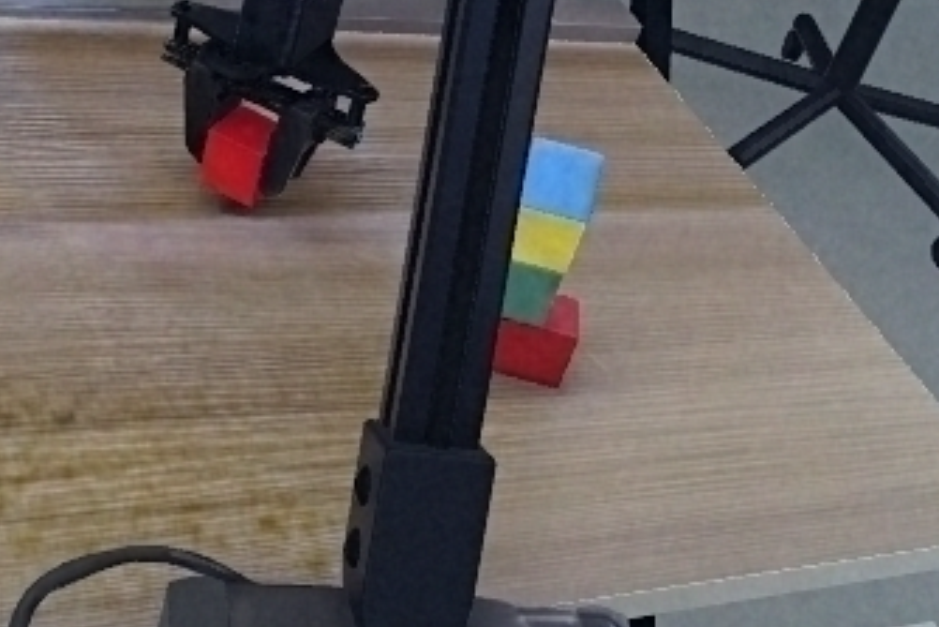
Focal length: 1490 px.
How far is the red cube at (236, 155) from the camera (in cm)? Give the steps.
Actual span ≈ 4.3 cm
Endpoints: (227, 196), (247, 106)
Span in the image = sqrt((247 - 227)^2 + (196 - 106)^2) = 92 px
Depth = focal length * actual span / span in the image = 1490 * 4.3 / 92 = 69.6 cm
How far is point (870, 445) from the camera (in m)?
0.677
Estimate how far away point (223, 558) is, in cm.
53.0
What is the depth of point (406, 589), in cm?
31.6
